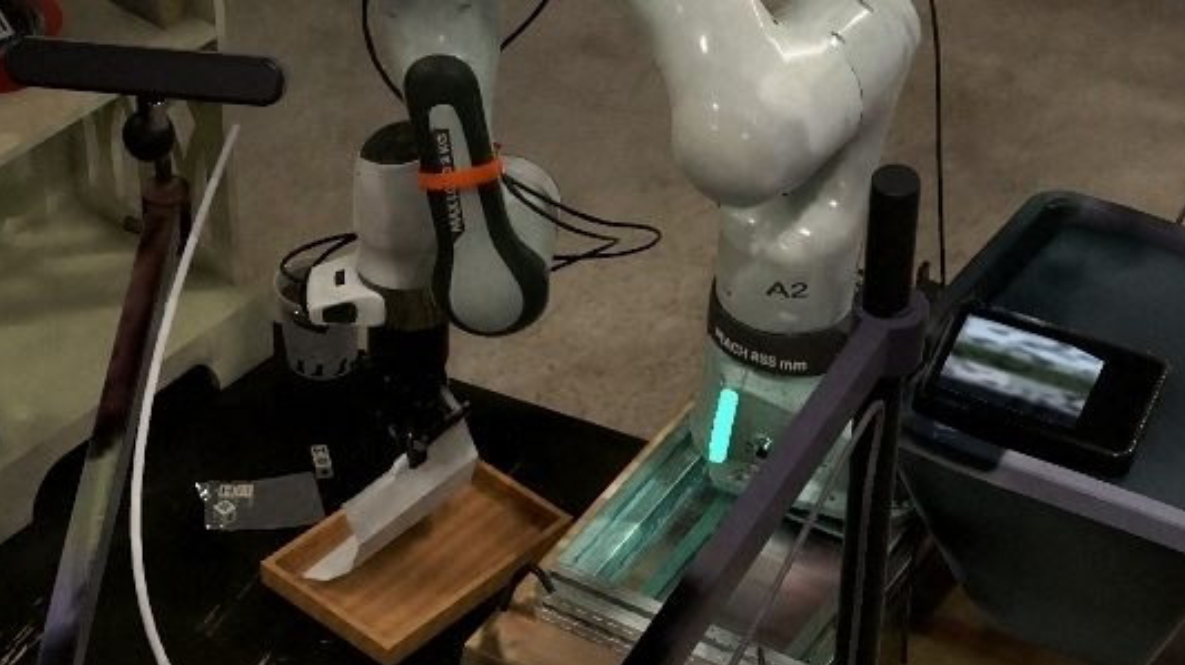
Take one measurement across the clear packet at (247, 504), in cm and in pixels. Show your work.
Physical size ≈ 11.0 cm
Opposite edges: (207, 508), (320, 497)
Apparent size = √((320 − 207)² + (508 − 497)²) = 114 px
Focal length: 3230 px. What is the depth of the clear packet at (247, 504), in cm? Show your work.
Depth = focal length × physical size ÷ apparent size = 3230 × 11.0 ÷ 114 = 311.7 cm
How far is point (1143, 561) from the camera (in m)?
2.373
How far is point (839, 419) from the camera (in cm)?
203.9
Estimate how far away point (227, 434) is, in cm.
321.9
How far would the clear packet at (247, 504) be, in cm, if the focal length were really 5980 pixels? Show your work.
Depth = focal length × physical size ÷ apparent size = 5980 × 11.0 ÷ 114 = 577.0 cm
